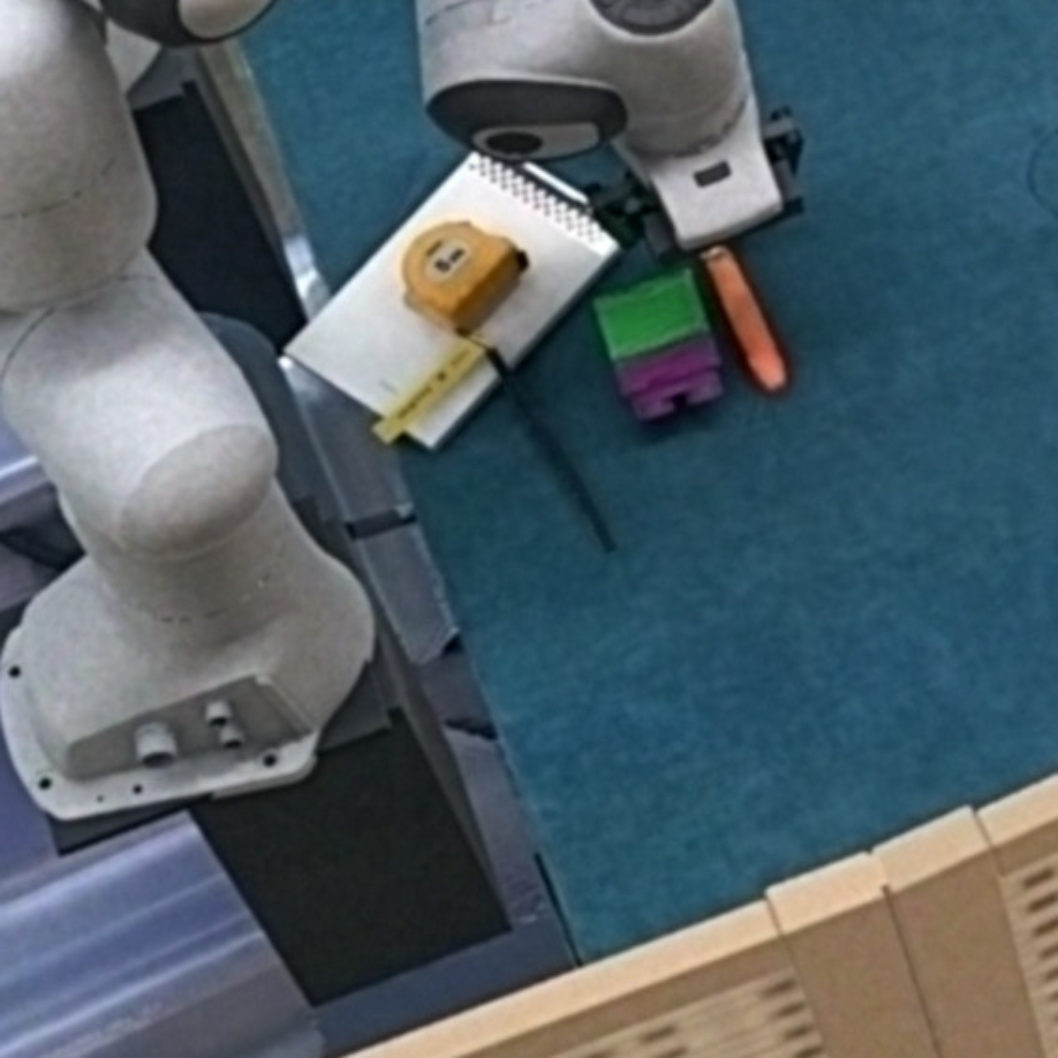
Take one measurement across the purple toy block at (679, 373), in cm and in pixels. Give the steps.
True span ≈ 6.1 cm
Edges: (623, 392), (720, 360)
Span in pixels = √((720 - 623)² + (392 - 360)²) = 102 px
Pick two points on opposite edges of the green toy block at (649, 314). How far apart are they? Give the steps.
True span ≈ 6.1 cm
Edges: (602, 330), (699, 298)
Span in pixels = √((699 - 602)² + (330 - 298)²) = 102 px
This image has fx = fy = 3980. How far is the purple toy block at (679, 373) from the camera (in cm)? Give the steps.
Distance from the camera = focal length × true span / span in pixels = 3980 × 6.1 / 102 = 238.0 cm
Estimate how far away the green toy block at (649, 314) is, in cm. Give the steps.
Distance from the camera = focal length × true span / span in pixels = 3980 × 6.1 / 102 = 238.0 cm
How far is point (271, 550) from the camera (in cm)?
223.2
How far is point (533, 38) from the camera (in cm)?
218.0
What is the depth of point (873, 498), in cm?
239.9
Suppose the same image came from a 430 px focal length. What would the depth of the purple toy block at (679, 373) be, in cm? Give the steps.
Distance from the camera = focal length × true span / span in pixels = 430 × 6.1 / 102 = 25.7 cm
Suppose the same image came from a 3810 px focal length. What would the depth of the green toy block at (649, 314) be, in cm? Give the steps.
Distance from the camera = focal length × true span / span in pixels = 3810 × 6.1 / 102 = 227.9 cm
